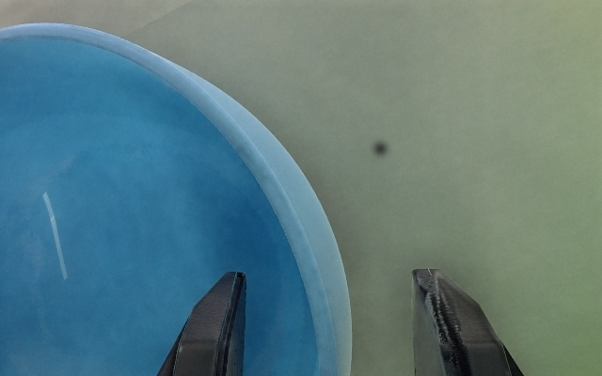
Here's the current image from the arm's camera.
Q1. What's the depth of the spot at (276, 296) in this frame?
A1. 6.6 in

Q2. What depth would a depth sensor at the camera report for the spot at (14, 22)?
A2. 8.0 in

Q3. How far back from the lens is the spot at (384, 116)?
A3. 6.1 in

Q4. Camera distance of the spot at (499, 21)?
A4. 5.5 in

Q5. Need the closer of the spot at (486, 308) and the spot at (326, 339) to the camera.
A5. the spot at (326, 339)

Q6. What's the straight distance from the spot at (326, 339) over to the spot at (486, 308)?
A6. 2.5 in

